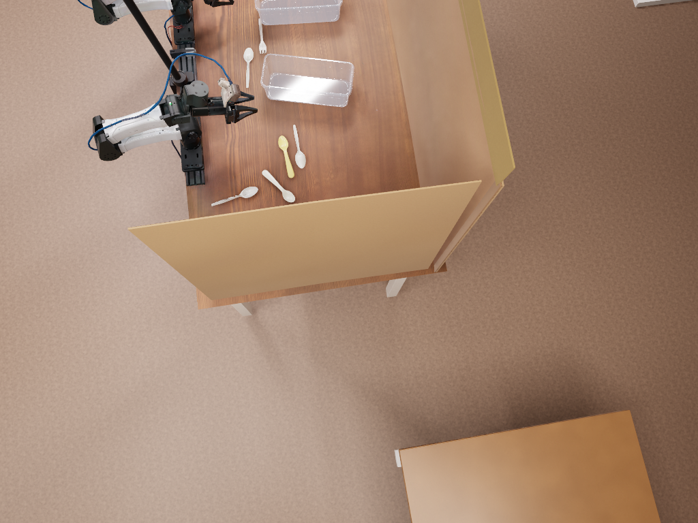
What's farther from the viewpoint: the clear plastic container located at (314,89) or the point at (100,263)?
point at (100,263)
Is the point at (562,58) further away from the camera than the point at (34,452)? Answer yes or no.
yes
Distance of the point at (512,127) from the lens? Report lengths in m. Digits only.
2.84
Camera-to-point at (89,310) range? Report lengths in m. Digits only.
2.56
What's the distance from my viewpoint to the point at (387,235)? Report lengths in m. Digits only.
1.42
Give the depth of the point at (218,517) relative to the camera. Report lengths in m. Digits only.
2.36
